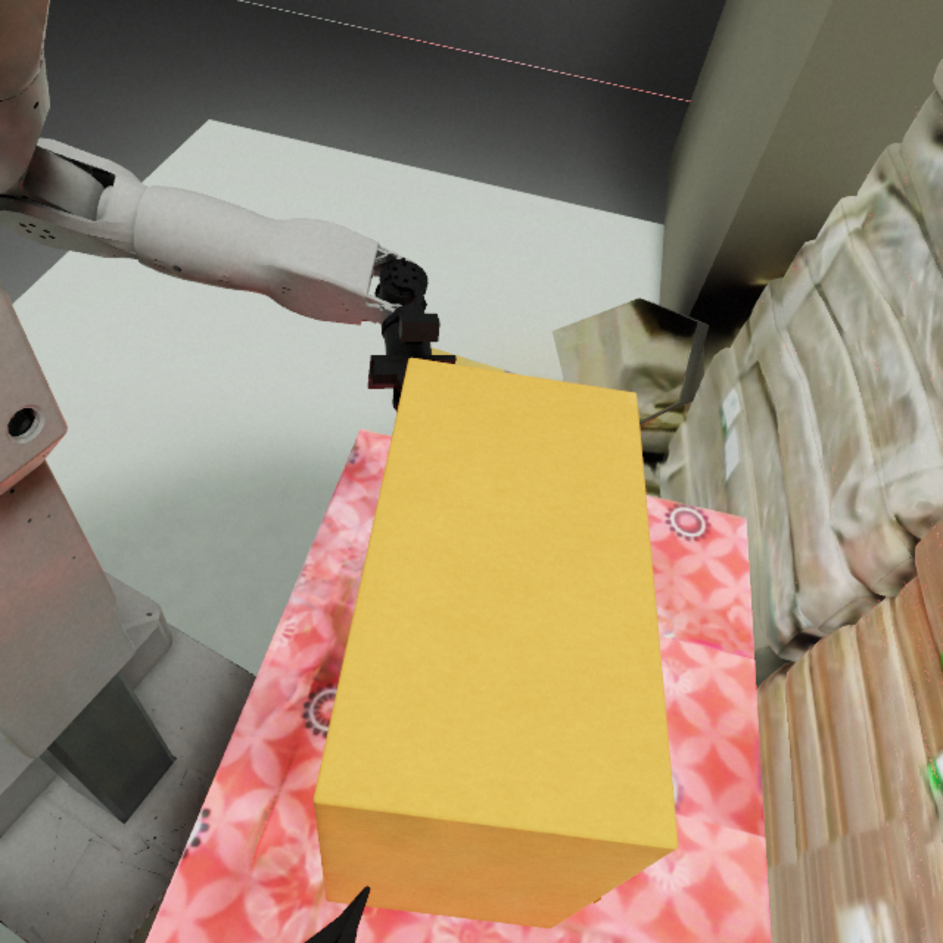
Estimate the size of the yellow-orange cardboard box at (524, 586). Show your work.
Physical span ≈ 50.1 cm
Edges: (483, 920), (550, 380)
Apparent span = √((550 − 483)² + (920 − 380)²) = 544 px
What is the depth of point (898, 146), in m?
1.155
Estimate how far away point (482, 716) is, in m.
0.477
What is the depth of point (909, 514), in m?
0.824
